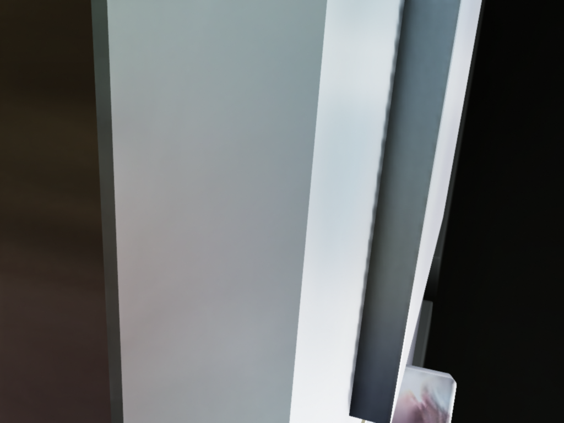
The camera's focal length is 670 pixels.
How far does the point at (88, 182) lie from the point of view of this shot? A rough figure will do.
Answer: 18 cm
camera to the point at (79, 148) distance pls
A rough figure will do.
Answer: 18 cm
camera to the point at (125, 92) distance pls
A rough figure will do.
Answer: 8 cm
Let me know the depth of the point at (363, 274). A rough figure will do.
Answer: 18 cm
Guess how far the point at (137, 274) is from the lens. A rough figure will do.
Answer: 9 cm
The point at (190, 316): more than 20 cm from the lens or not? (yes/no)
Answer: no
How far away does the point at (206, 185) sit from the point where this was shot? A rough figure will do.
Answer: 9 cm
